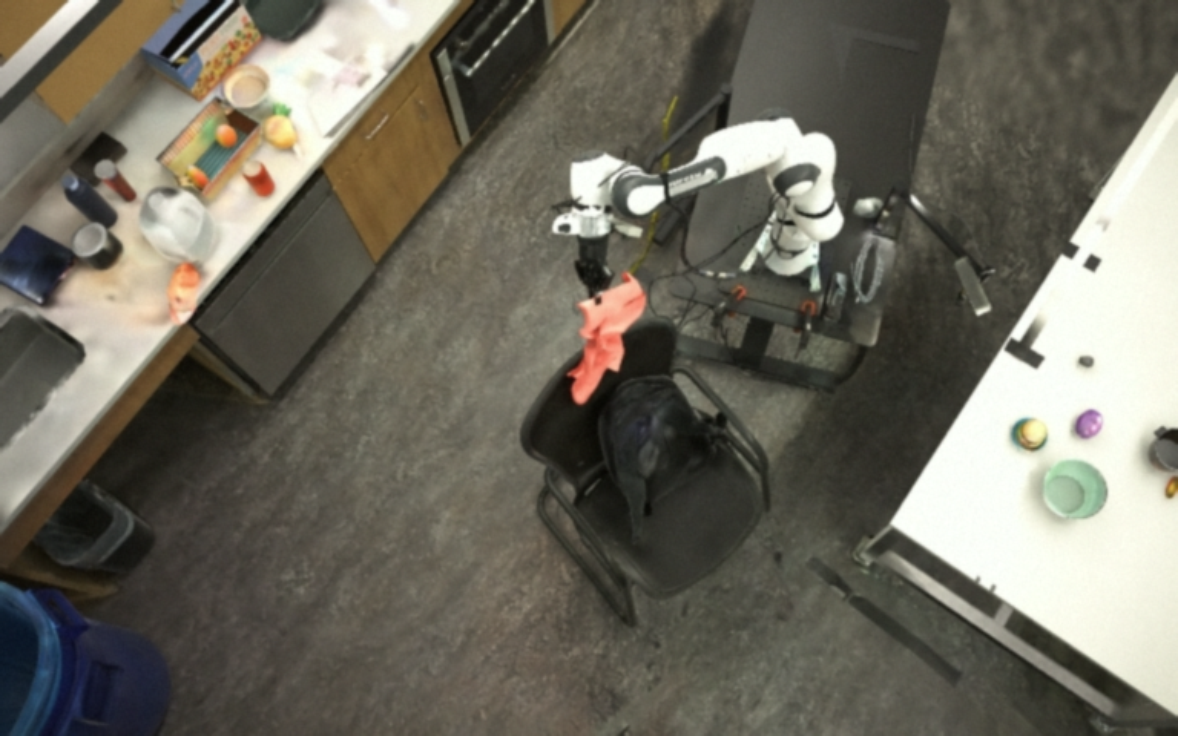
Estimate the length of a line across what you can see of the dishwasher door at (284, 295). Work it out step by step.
Physical size ≈ 59.6 cm
Edge pixels: (230, 358), (349, 220)
Size in pixels = √((349 - 230)² + (358 - 220)²) = 182 px
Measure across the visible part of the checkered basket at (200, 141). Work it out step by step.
Physical size ≈ 19.0 cm
Edge pixels: (185, 126), (237, 170)
Size in pixels = √((237 - 185)² + (170 - 126)²) = 68 px
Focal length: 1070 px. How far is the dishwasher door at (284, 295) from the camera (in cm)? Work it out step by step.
Distance = focal length · physical size / size in pixels = 1070 · 59.6 / 182 = 350.4 cm
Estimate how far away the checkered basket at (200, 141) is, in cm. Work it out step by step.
Distance = focal length · physical size / size in pixels = 1070 · 19.0 / 68 = 299.0 cm
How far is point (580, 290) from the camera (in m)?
3.98
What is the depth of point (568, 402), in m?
2.92
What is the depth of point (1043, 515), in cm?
285.4
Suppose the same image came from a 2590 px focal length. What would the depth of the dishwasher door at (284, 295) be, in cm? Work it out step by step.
Distance = focal length · physical size / size in pixels = 2590 · 59.6 / 182 = 848.2 cm
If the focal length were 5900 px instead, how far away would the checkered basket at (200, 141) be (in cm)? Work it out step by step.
Distance = focal length · physical size / size in pixels = 5900 · 19.0 / 68 = 1648.5 cm
